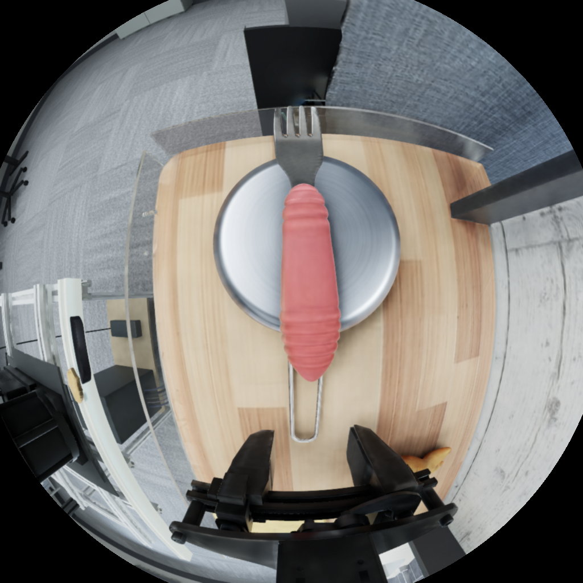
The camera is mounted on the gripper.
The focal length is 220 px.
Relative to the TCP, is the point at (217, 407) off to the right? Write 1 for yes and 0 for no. 0
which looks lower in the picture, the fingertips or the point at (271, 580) the point at (271, 580)
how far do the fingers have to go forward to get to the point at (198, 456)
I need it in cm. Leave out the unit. 2.4
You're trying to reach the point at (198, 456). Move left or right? left
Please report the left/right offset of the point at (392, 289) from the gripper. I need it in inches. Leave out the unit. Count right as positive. 2.0
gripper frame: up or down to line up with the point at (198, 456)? down
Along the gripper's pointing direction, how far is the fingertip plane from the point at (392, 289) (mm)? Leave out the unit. 23
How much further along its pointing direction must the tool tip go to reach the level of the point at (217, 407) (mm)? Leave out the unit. 23
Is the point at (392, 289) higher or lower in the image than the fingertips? higher
